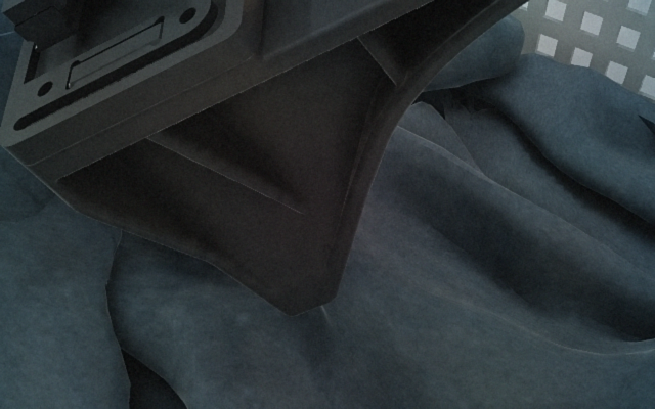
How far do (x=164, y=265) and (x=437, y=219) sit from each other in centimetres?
7.3

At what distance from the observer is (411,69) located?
226mm

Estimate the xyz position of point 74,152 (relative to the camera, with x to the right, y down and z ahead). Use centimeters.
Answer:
(-4.2, -0.8, 23.3)

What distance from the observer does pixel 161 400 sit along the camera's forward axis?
1.088 ft

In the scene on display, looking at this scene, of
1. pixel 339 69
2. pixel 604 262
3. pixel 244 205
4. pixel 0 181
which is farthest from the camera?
pixel 604 262

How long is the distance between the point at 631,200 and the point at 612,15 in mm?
63

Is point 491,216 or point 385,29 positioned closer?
point 385,29

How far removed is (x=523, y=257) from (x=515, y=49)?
7.2 cm

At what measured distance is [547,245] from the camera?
1.155 ft

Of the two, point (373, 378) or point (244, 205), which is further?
point (373, 378)

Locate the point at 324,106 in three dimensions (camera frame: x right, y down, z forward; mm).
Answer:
(0, -17, 248)

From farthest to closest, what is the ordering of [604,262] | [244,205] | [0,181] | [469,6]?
[604,262] → [0,181] → [244,205] → [469,6]

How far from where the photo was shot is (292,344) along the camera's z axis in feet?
1.081

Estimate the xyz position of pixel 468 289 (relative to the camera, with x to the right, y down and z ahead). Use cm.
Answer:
(3.4, 2.1, 34.5)

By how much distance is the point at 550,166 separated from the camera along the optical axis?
40.5cm

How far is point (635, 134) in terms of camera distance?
40.6 centimetres

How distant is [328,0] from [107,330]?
0.125m

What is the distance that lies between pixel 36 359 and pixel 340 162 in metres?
0.091

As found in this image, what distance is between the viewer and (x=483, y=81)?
40.9 centimetres

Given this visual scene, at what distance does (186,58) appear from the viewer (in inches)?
8.54

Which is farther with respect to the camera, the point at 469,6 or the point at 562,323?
the point at 562,323

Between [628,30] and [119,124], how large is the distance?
325 mm

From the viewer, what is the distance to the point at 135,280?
0.330 metres
